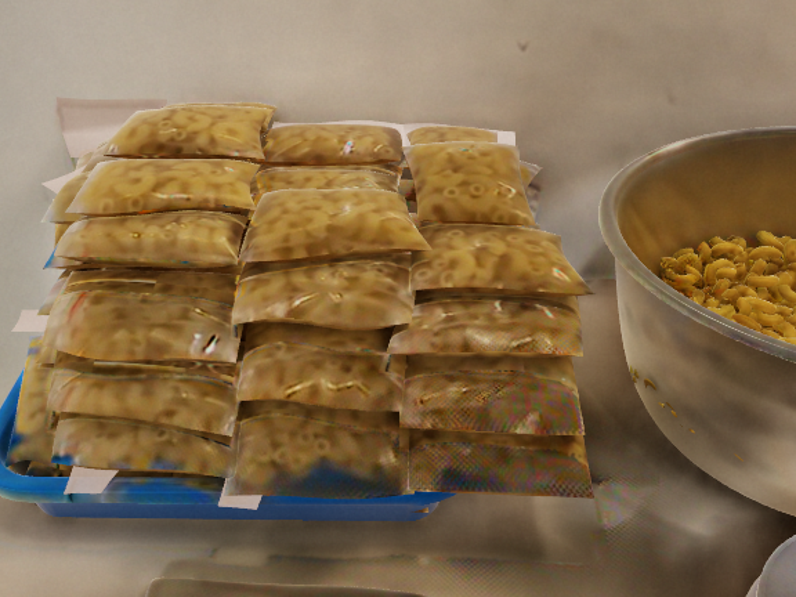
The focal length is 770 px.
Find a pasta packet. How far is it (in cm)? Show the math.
Location: (538, 259)
Edge pixels: (410, 254), (570, 264)
Size in pixels = √((570 − 410)² + (264 − 254)²) = 160 px
Physical size ≈ 6.4 cm
Distance from the camera = focal length × physical size / size in pixels = 770 × 6.4 / 160 = 30.8 cm
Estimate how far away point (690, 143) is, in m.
0.40
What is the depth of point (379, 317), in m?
0.30
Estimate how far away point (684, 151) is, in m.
0.40
